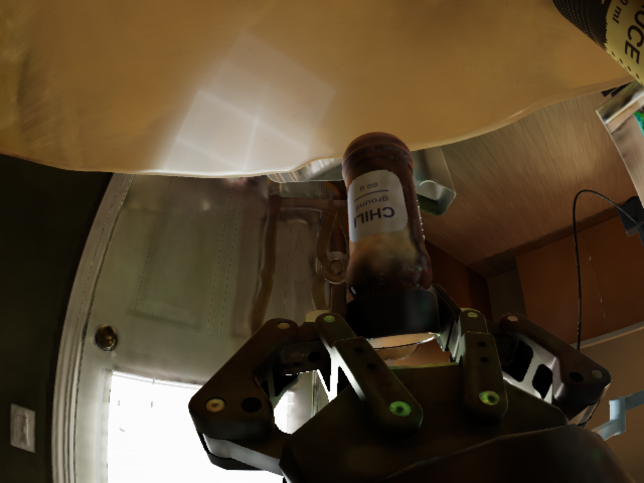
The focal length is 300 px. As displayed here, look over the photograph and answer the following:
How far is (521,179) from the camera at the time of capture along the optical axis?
1406mm

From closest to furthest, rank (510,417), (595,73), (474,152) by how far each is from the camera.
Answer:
(510,417) < (595,73) < (474,152)

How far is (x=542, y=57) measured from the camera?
172mm

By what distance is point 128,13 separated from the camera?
0.150 meters

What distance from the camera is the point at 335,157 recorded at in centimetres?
30.9

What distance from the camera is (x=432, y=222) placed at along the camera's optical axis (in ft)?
6.100

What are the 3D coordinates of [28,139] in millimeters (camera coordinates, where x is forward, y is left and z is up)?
(243, 377, 131)

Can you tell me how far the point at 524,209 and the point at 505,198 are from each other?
0.785ft

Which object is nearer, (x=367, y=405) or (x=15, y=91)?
(x=367, y=405)

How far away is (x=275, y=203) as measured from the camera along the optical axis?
34.22 inches

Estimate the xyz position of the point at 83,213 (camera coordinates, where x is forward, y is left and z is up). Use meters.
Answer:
(0.710, 0.717, 0.083)

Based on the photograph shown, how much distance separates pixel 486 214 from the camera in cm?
174.2

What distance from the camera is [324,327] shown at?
0.112 metres

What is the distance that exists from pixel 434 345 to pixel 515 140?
1252 mm

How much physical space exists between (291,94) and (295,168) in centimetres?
10.0

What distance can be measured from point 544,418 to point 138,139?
0.374 m
